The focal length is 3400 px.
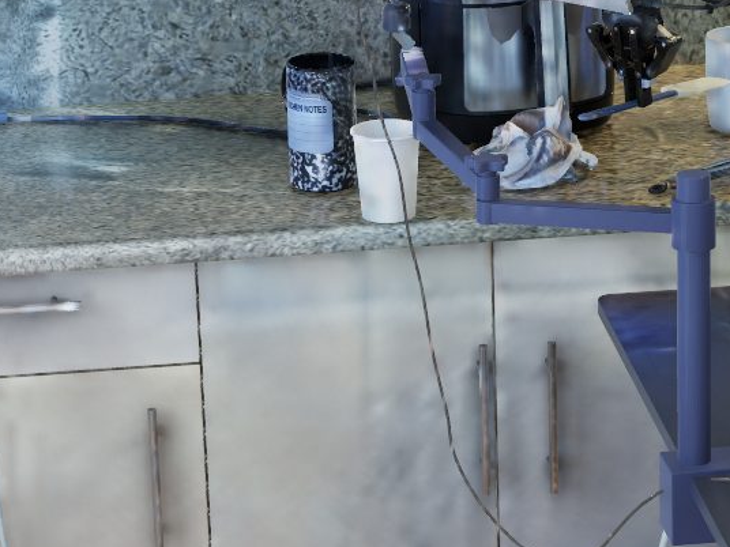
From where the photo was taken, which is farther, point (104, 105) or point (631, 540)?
point (104, 105)

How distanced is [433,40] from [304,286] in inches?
15.93

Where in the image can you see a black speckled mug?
(330,151)

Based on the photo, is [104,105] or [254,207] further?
[104,105]

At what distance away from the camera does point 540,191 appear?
4185 millimetres

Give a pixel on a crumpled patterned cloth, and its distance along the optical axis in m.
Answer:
(556, 147), 4.172 m

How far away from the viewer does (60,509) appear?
4.186m

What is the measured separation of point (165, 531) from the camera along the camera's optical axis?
4.212 metres

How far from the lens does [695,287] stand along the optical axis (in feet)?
11.063

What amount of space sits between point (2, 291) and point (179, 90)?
636 mm

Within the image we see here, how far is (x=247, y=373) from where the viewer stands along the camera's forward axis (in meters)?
4.158

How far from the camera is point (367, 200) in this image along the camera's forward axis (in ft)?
13.404

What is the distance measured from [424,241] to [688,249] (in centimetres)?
77.9

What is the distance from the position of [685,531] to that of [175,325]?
2.968 feet

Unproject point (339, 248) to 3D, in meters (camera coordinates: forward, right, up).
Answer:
(4.083, -0.030, 0.030)

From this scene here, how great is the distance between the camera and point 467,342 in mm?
4179

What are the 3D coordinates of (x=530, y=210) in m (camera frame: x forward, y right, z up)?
(3.405, 0.165, 0.063)

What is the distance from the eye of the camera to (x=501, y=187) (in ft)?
13.693
